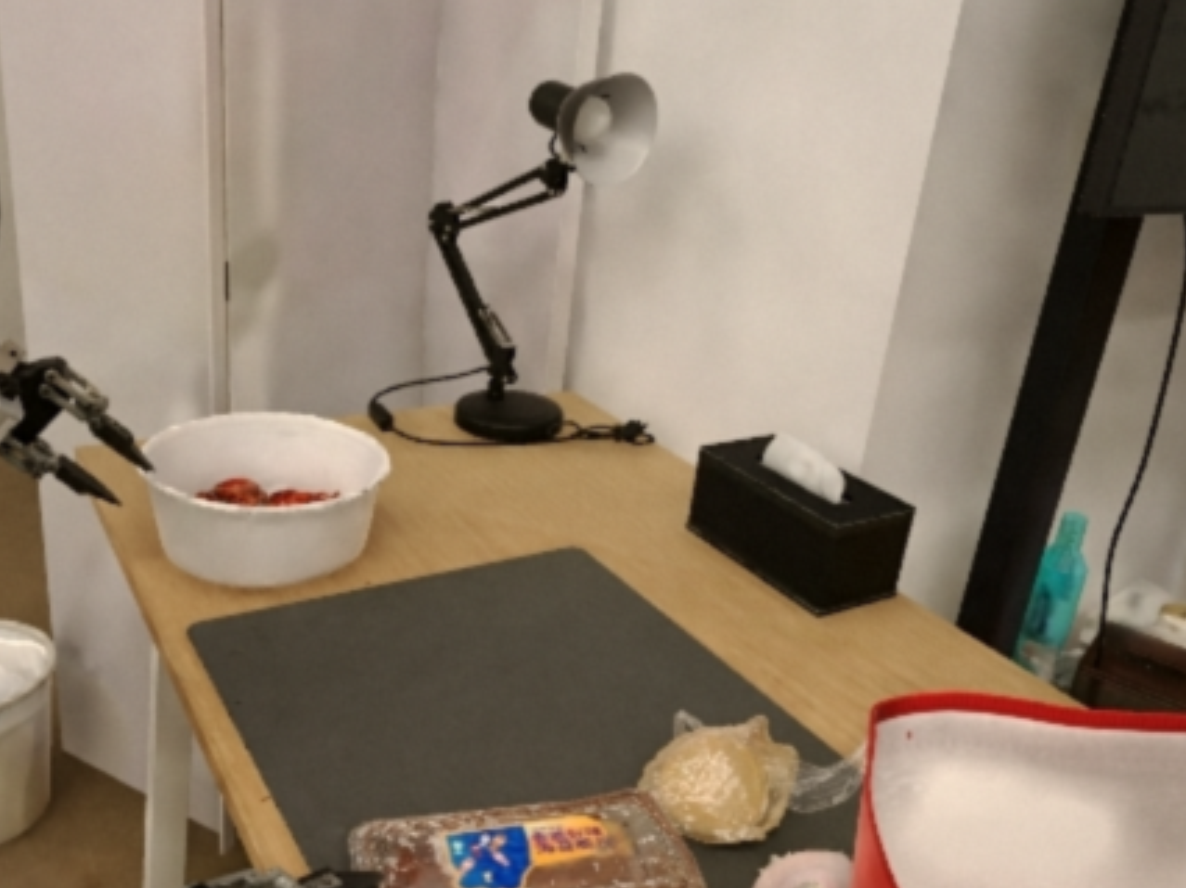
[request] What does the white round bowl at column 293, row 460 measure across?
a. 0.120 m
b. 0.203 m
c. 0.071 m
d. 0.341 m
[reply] b
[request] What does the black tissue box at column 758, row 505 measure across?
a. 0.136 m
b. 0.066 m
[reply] a
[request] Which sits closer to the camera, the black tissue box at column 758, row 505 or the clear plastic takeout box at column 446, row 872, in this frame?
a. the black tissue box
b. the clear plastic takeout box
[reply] b
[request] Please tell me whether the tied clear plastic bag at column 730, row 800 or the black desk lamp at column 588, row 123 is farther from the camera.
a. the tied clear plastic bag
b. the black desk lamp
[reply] b
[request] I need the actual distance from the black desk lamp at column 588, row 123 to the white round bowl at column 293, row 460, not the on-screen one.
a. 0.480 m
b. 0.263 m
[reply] a
